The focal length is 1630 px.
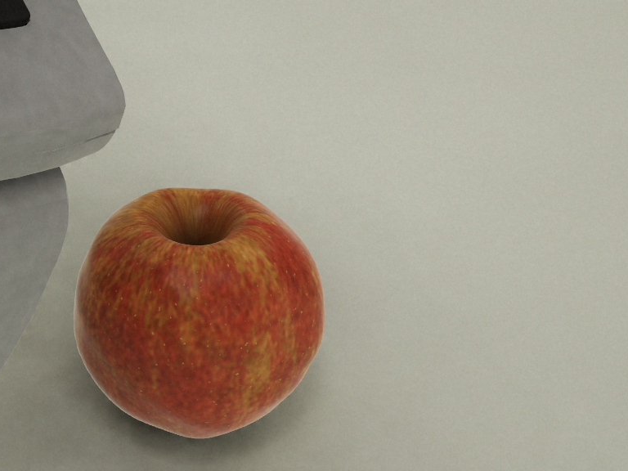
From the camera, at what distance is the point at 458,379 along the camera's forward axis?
1.789 feet

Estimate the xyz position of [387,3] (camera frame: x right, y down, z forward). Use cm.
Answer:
(3.2, -10.2, 71.7)

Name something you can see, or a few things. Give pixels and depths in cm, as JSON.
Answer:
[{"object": "red apple", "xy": [231, 322], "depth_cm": 46.5}]

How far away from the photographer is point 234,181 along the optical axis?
61.1 cm

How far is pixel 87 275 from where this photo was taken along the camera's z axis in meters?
0.482

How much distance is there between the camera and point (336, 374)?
54.0 cm

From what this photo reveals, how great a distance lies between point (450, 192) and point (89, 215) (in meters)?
0.138

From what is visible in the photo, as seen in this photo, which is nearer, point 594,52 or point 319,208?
point 319,208

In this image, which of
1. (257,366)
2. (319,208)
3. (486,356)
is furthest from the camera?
(319,208)

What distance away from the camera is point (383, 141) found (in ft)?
2.103

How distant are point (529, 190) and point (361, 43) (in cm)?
11.0

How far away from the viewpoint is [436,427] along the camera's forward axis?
0.527 meters

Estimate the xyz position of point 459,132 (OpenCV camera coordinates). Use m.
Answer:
(0.058, -0.041, 0.651)

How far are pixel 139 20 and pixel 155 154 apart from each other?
0.092 m

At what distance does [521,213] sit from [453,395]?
10.3 centimetres

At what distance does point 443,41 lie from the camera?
700 millimetres

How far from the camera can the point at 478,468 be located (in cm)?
51.6

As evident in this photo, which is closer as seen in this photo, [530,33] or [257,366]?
[257,366]
